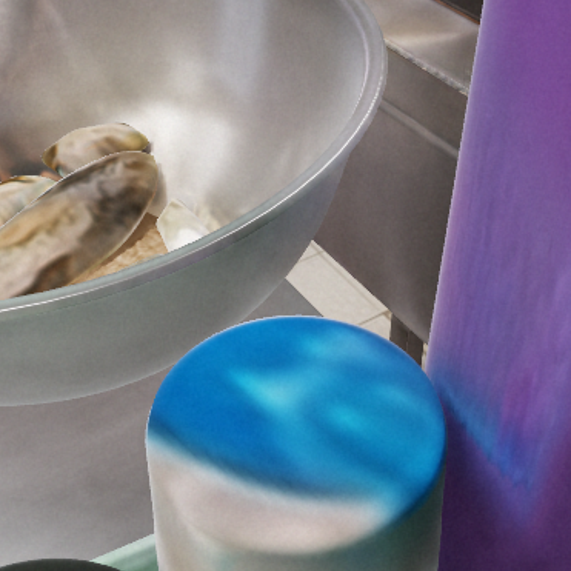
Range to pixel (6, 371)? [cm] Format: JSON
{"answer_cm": 29.5}

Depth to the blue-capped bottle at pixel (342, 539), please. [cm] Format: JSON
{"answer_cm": 14.6}

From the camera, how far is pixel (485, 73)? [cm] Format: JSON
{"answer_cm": 13.7}

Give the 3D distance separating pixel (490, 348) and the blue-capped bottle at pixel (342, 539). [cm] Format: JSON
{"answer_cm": 4.1}

